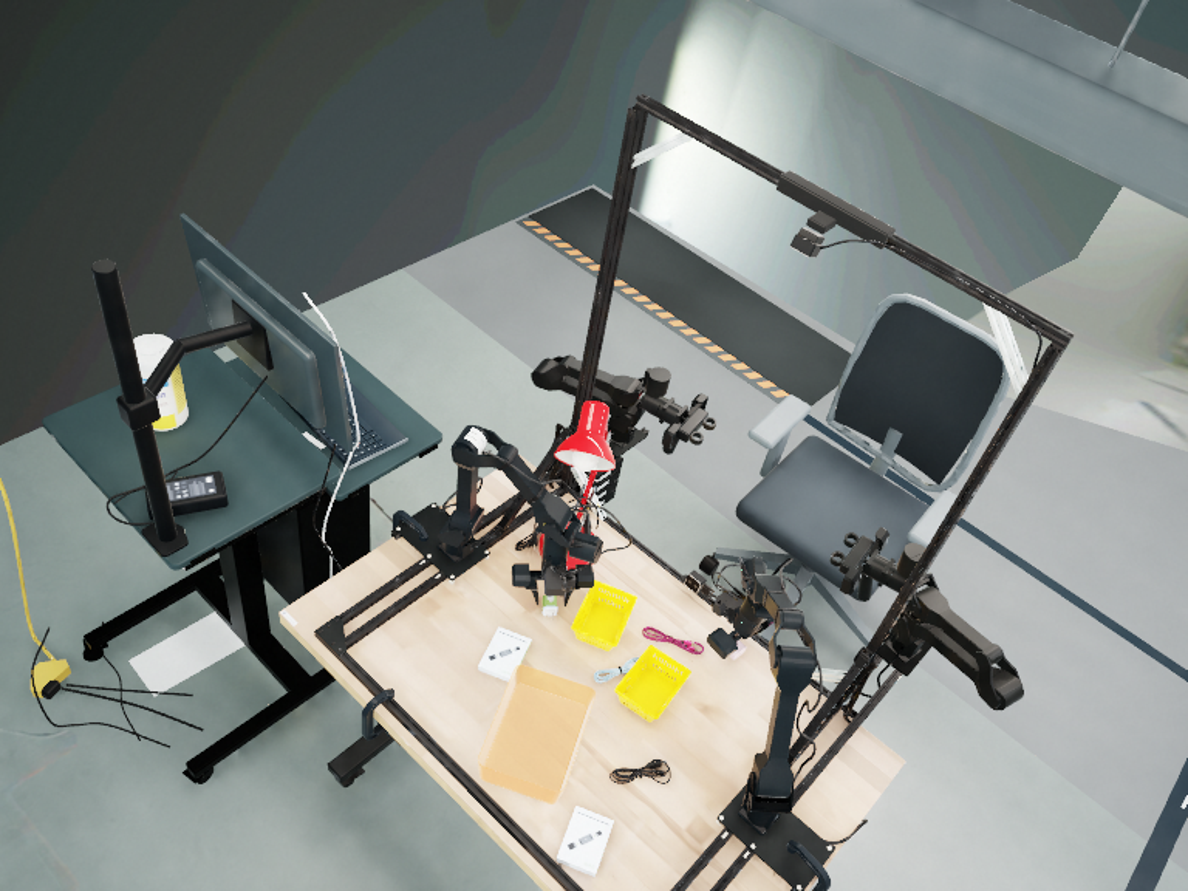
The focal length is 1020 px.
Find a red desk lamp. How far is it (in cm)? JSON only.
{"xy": [590, 430], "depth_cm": 215.4}
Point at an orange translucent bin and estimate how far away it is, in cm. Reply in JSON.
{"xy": [543, 701], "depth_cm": 221.4}
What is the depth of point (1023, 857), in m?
2.991
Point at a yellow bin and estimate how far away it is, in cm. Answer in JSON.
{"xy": [594, 614], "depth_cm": 239.4}
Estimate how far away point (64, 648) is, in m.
3.009
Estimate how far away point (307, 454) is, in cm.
242.5
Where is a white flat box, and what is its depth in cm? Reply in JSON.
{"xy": [585, 848], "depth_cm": 198.8}
